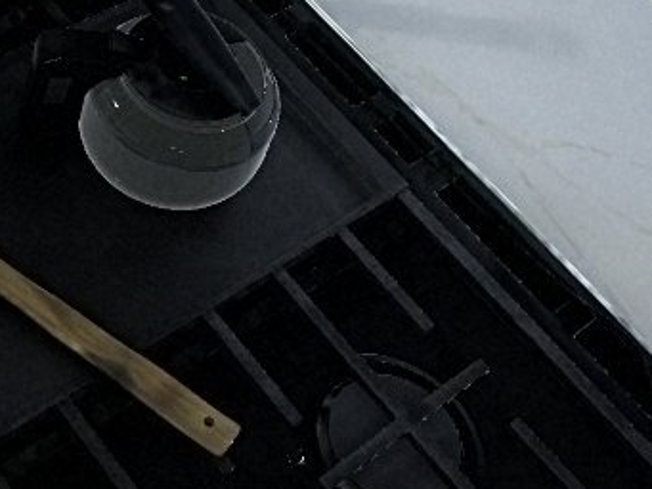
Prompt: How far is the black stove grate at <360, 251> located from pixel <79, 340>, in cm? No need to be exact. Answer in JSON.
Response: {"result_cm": 21}

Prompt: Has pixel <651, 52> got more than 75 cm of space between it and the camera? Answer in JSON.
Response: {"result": true}

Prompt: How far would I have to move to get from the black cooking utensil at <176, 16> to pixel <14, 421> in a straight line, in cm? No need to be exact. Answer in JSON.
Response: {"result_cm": 26}

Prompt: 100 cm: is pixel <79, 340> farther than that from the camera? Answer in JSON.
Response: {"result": false}

